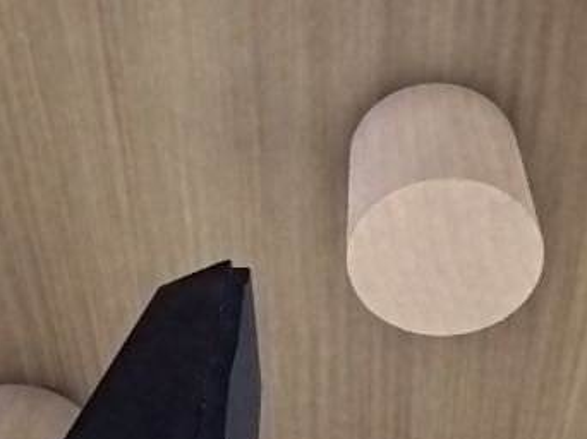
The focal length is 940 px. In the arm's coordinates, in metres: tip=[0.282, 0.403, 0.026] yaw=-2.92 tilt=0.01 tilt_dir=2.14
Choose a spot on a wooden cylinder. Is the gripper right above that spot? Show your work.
Wooden cylinder: pixel (452, 192)
Spot straight below the gripper: (445, 259)
Gap right in the image ≈ 0.001 m
Gap up in the image ≈ 0.012 m
Image right, in the arm's axes = (cos(yaw), sin(yaw)) = (cos(-2.92), sin(-2.92)) = (-0.976, -0.220)
Image up, in the arm's axes = (-sin(yaw), cos(yaw)) = (0.220, -0.976)
Move = gap right · image right + gap up · image up = 0.001 · (-0.976, -0.220) + 0.012 · (0.220, -0.976) = (0.002, -0.012) m
Goal = tip + move = (0.282, 0.403) + (0.002, -0.012) = (0.284, 0.391) m
Distance to move = √(0.002² + (-0.012)²) = 0.012 m
Lined up (within 0.02 m)? 0.012 < 0.02, so yes
